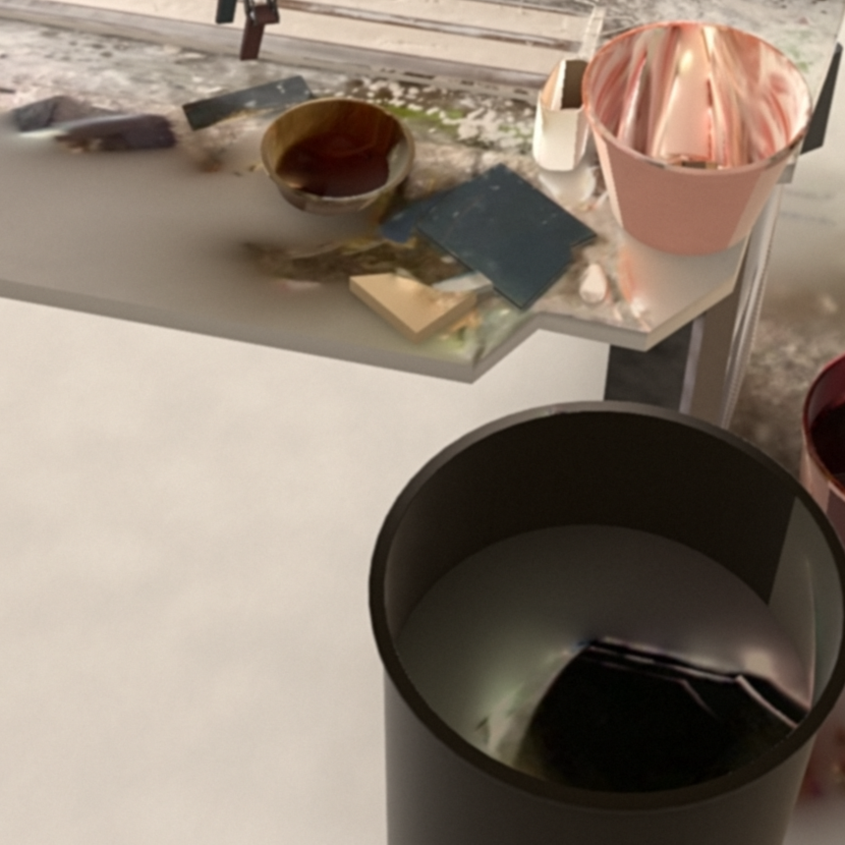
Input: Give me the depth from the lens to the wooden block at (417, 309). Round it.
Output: 2.3 metres
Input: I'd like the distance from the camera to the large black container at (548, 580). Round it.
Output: 2.4 metres
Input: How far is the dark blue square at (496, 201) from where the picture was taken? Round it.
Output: 2.4 metres
